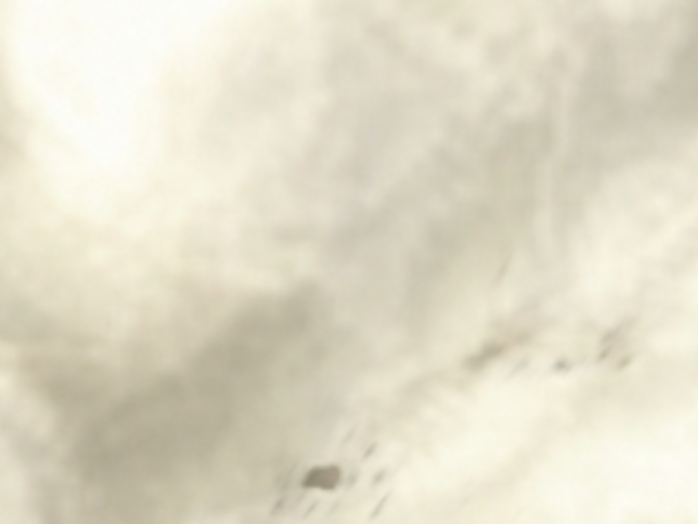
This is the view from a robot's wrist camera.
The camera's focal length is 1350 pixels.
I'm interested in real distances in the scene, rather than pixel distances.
Prompt: Please determine how far apart pixel (x=219, y=288) and pixel (x=163, y=23) are. Tell me briefly.
Response: roughly 1.9 cm

Prompt: Find the distance between pixel (x=219, y=288) and the camera. Answer in a sentence.
Response: I'd say 8.6 cm.

Prompt: Pixel (x=446, y=57) or pixel (x=546, y=428), which one's closer? Tell me briefly.
Response: Looks like pixel (x=446, y=57).

